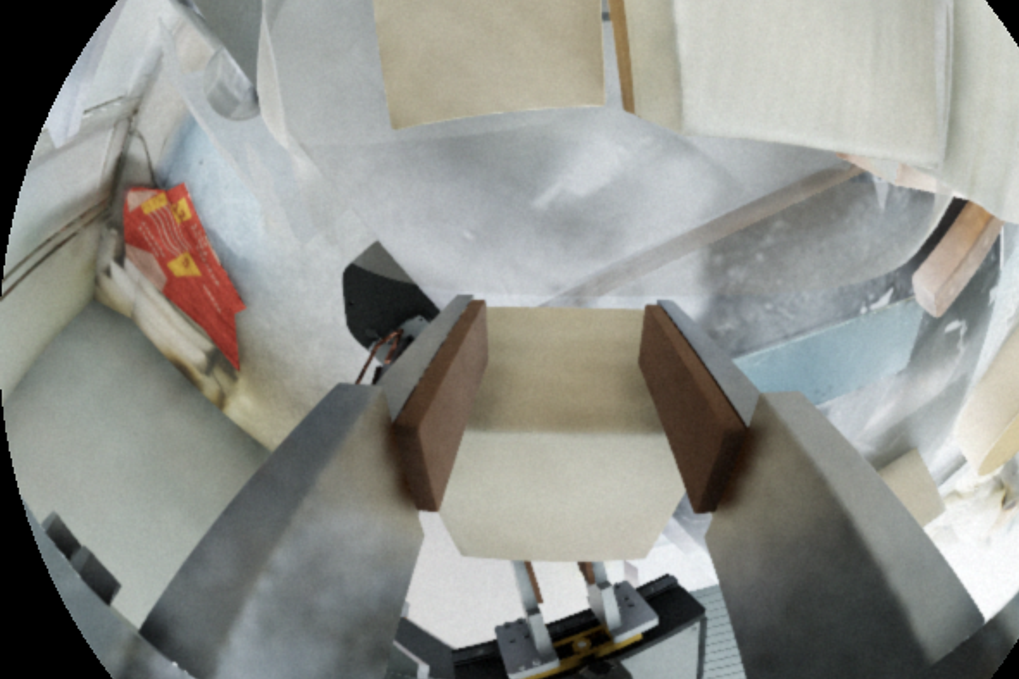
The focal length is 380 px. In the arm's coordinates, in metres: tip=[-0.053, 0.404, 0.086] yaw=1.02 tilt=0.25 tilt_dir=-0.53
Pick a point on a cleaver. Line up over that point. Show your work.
Cleaver: at (962, 252)
Where the gripper would land: (561, 221)
Gap right in the image ≈ 0.222 m
Gap up in the image ≈ 0.020 m (as if seen from straight overhead; perspective puts the point's pixel below the landing spot)
Image right, in the arm's axes = (cos(yaw), sin(yaw)) = (cos(1.02), sin(1.02)) = (0.523, 0.852)
Image up, in the arm's axes = (-sin(yaw), cos(yaw)) = (-0.852, 0.523)
Move = gap right × image right + gap up × image up = 0.222 × (0.523, 0.852) + 0.020 × (-0.852, 0.523) = (0.099, 0.200) m
New position = tip + move = (-0.053, 0.404) + (0.099, 0.200) = (0.046, 0.604) m
Distance to move = √(0.099² + 0.200²) = 0.223 m
Lined up before moving (within 0.02 m)? 0.223 ≥ 0.02, so no
